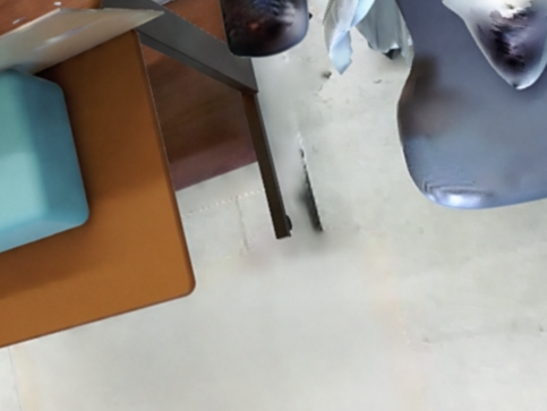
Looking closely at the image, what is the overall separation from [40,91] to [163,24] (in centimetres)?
28.5

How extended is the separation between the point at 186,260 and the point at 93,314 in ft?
0.564

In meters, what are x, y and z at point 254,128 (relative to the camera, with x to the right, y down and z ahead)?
(-0.041, -0.154, 1.819)

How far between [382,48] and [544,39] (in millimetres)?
402

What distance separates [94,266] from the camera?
1303mm

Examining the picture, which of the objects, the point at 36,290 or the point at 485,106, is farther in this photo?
the point at 36,290

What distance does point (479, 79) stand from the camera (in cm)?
122.9

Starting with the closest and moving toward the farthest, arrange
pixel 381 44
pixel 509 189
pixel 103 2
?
pixel 509 189
pixel 103 2
pixel 381 44

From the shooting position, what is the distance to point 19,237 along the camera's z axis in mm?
1272

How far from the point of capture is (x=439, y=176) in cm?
123.9

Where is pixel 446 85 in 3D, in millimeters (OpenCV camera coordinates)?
(229, -159, 1245)

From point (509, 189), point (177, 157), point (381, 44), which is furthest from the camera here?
point (177, 157)

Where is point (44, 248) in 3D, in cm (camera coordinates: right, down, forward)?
(-35.1, 6.5, 133.7)

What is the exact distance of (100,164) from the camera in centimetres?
131.3

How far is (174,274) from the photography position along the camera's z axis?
1.255 meters

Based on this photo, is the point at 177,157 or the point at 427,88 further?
the point at 177,157

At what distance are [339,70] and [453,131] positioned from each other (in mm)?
177

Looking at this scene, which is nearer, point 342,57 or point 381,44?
point 342,57

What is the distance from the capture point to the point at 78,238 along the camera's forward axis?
1317 mm

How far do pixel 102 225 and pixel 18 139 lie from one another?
18.3 centimetres

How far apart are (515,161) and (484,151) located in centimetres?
4.2

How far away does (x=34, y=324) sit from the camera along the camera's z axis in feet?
4.375

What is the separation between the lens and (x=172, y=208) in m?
1.266
